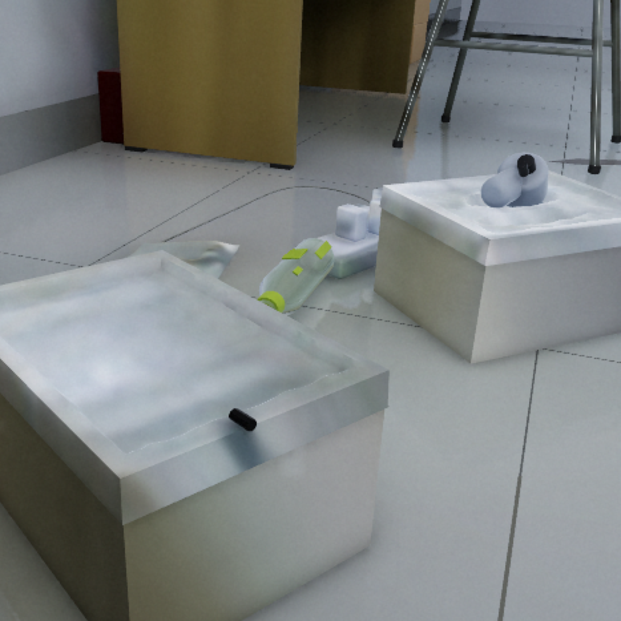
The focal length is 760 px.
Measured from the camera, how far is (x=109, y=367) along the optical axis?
50.0 cm

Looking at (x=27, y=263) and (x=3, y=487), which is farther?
(x=27, y=263)

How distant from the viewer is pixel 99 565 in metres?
0.439

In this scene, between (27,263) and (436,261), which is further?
(27,263)

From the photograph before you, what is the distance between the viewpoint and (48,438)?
0.449m

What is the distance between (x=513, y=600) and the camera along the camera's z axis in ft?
1.718

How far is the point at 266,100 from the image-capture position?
61.62 inches

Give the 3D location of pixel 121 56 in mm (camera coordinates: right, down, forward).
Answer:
(-405, -545, 1628)

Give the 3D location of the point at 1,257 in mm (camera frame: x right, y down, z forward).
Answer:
(-437, -75, 1064)

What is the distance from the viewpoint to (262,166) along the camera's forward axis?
63.62 inches

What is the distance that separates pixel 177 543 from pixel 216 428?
68 millimetres

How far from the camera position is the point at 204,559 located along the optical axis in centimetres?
44.5

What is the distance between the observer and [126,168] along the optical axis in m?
1.557

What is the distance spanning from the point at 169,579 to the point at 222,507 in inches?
1.97

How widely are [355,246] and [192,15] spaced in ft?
2.465

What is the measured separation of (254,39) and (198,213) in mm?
447

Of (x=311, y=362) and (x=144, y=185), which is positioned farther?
(x=144, y=185)

